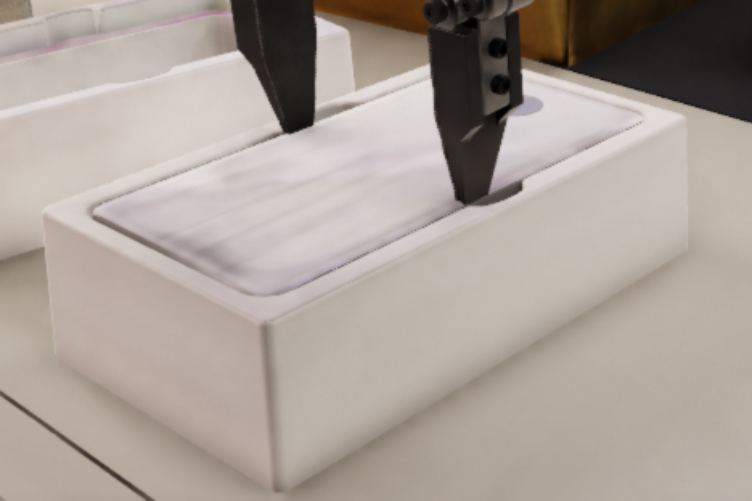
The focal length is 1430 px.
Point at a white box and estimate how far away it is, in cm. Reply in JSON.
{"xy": [400, 347], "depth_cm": 36.5}
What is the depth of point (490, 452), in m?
0.359
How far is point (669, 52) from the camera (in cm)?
63.2
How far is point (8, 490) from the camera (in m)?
0.348
